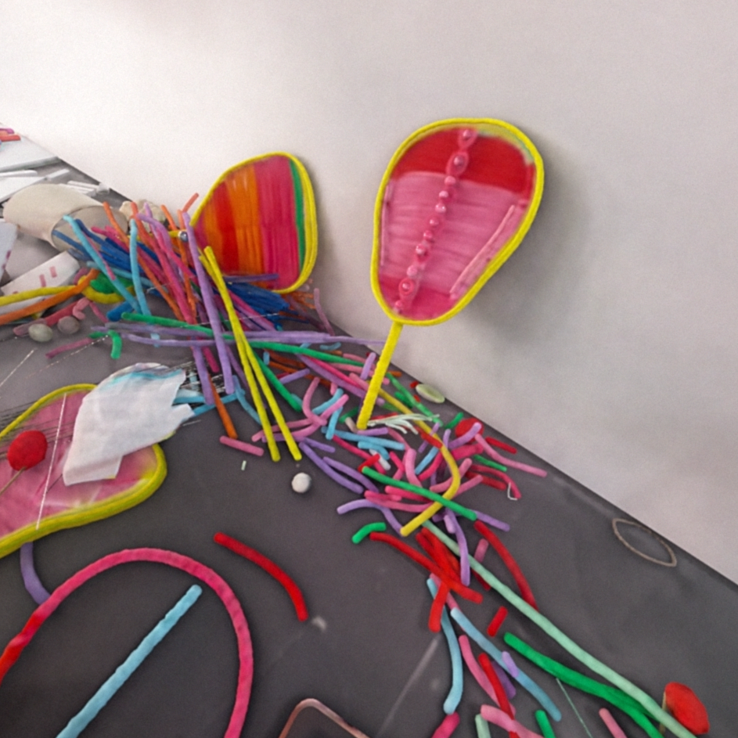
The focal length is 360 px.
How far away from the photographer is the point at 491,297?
0.34 meters

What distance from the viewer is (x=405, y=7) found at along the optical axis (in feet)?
1.03

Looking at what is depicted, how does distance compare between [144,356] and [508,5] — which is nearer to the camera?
[508,5]

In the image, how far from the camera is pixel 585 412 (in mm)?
326

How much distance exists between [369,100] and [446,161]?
0.380 ft

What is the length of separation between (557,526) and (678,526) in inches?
3.97

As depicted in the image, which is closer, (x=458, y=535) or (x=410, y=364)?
(x=458, y=535)

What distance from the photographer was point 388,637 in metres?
0.26

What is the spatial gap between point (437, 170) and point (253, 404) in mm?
296

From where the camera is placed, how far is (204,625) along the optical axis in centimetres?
25.2

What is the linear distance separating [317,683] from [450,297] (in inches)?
11.88

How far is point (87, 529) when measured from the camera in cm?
28.9

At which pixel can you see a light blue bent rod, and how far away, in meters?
[452,702], 0.228 meters

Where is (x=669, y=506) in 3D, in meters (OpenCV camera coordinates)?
(0.265, 0.121, 0.308)

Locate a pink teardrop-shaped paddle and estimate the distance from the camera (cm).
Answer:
(466, 233), 31.1 cm

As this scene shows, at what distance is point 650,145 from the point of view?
24.5cm

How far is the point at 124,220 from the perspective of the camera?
0.60m

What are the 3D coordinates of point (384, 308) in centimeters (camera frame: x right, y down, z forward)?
(1.6, -5.9, 34.7)

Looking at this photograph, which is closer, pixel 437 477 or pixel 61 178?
pixel 437 477

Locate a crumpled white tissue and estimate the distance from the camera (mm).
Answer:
[109,423], 325 mm
